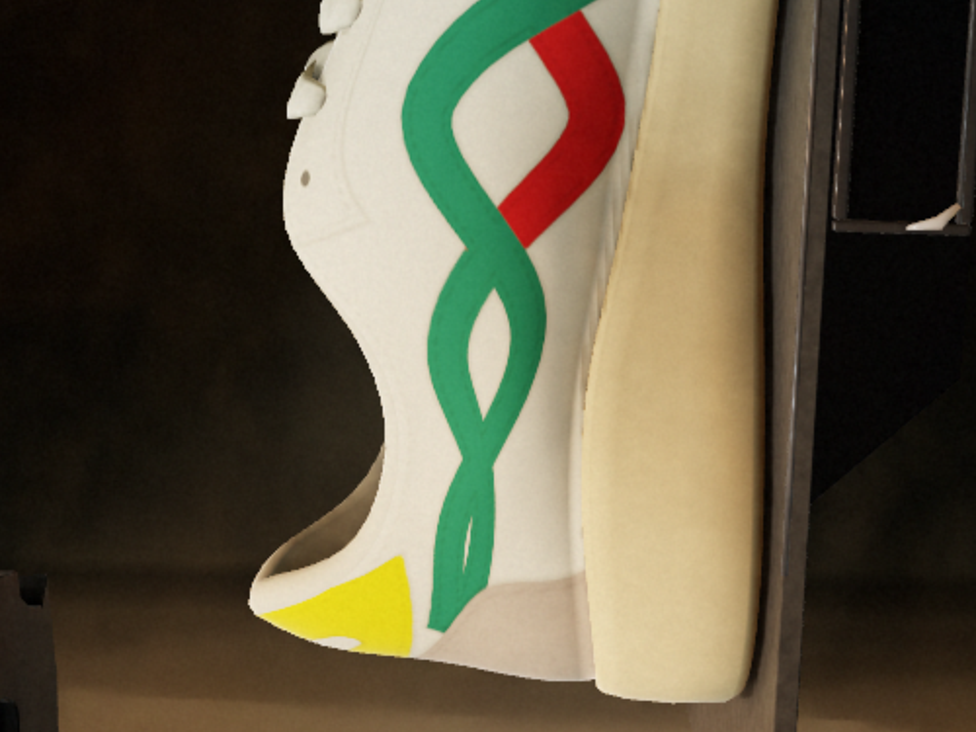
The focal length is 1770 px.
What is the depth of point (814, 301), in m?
0.286
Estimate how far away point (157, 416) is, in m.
0.415
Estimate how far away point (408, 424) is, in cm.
29.9
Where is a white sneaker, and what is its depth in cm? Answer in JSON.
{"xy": [592, 512], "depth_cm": 29.9}
